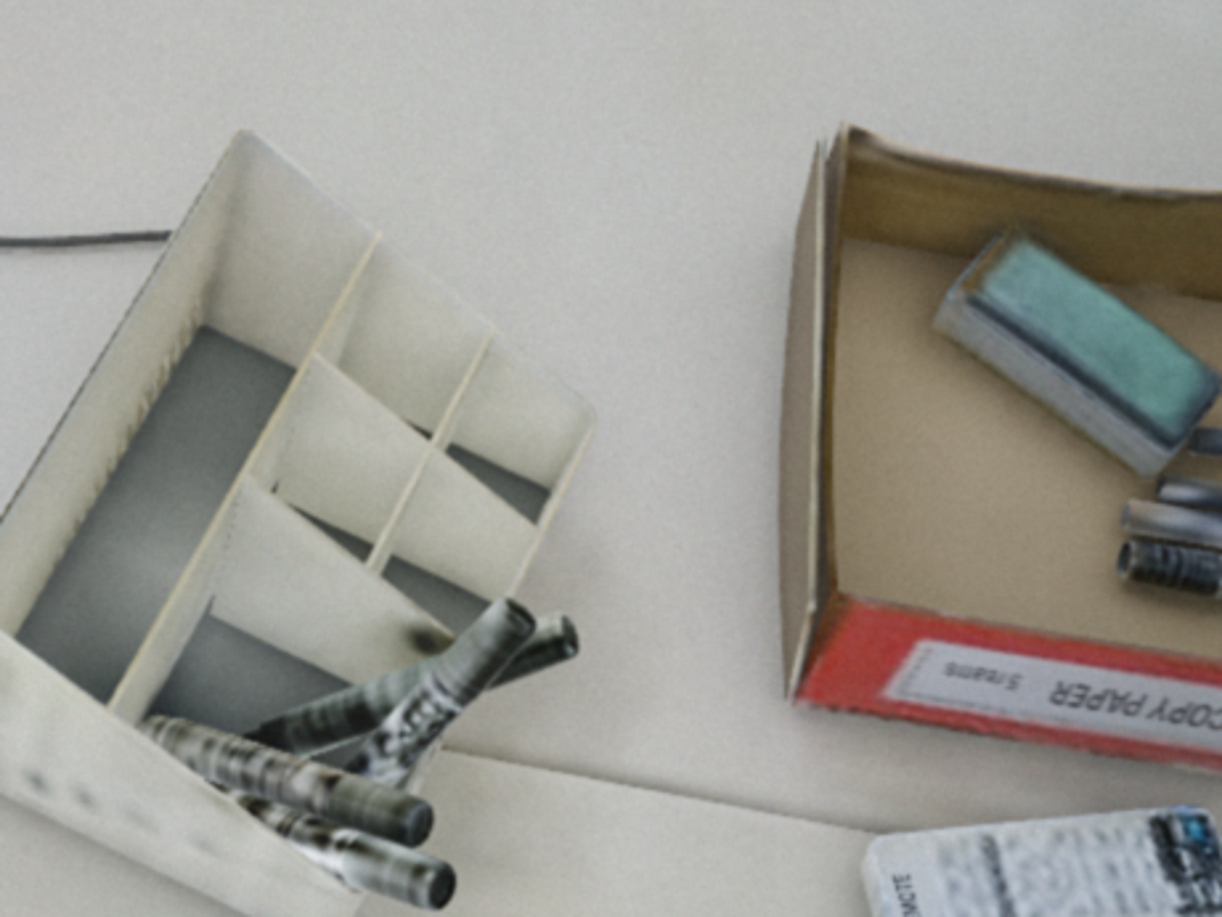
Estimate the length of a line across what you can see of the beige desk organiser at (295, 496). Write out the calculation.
Physical size ≈ 24.0 cm
Edges: (108, 844), (404, 252)
Size in pixels = √((404 − 108)² + (844 − 252)²) = 662 px
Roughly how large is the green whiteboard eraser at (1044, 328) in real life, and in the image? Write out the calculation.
Physical size ≈ 10.9 cm
Edges: (965, 271), (1192, 433)
Size in pixels = √((1192 − 965)² + (433 − 271)²) = 279 px
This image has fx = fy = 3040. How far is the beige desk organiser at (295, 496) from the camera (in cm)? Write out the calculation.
Distance = focal length × physical size / size in pixels = 3040 × 24.0 / 662 = 110.2 cm
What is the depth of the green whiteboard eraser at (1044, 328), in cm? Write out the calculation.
Distance = focal length × physical size / size in pixels = 3040 × 10.9 / 279 = 118.8 cm
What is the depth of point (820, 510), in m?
1.11
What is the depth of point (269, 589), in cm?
108.1
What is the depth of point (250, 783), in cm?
104.2
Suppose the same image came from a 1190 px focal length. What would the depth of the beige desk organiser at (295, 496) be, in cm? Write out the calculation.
Distance = focal length × physical size / size in pixels = 1190 × 24.0 / 662 = 43.1 cm
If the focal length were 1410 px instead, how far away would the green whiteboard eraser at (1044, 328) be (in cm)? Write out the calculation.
Distance = focal length × physical size / size in pixels = 1410 × 10.9 / 279 = 55.1 cm
